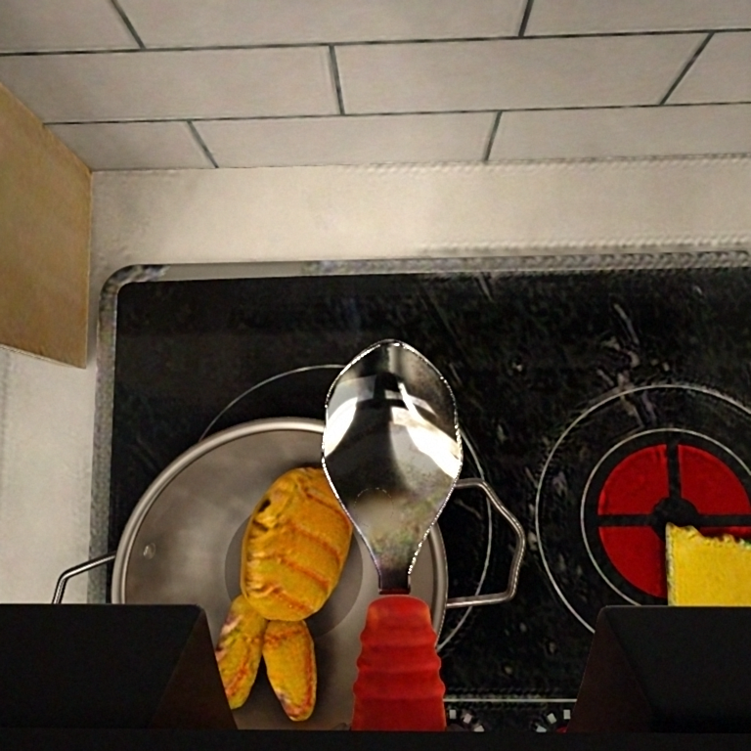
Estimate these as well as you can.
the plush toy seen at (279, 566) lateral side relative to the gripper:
Left.
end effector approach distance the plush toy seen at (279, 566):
6.5 centimetres.
